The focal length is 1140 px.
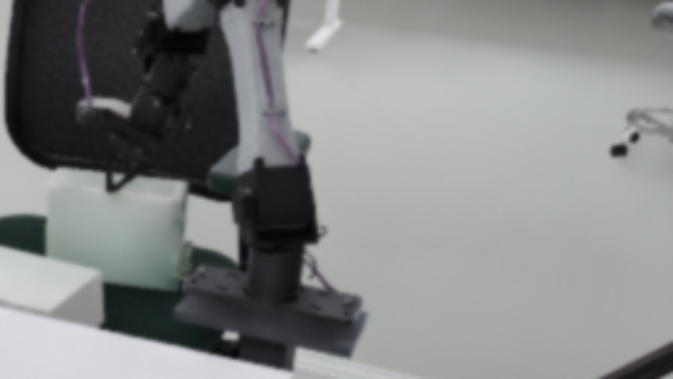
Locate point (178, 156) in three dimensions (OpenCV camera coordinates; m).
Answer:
(-0.259, -0.055, 1.865)

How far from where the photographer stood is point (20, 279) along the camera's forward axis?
146.3 centimetres

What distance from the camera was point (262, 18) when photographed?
130.4 centimetres

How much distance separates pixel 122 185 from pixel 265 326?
1.300ft

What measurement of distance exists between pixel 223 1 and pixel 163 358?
41.1cm

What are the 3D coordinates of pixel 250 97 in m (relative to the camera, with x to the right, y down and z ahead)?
(-0.097, -0.104, 1.287)

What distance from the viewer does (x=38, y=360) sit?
3.853 feet

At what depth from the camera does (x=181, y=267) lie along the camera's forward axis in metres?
1.68

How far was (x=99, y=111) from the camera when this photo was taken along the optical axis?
5.231 feet

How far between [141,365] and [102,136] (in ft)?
2.50

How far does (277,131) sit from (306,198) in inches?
3.20

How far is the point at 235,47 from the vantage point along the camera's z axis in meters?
1.31

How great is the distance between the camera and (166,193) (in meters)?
1.62

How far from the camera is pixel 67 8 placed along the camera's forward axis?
1838 millimetres

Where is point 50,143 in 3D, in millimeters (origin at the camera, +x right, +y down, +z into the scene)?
(-481, -79, 1888)

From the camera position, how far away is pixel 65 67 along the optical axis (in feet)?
6.06
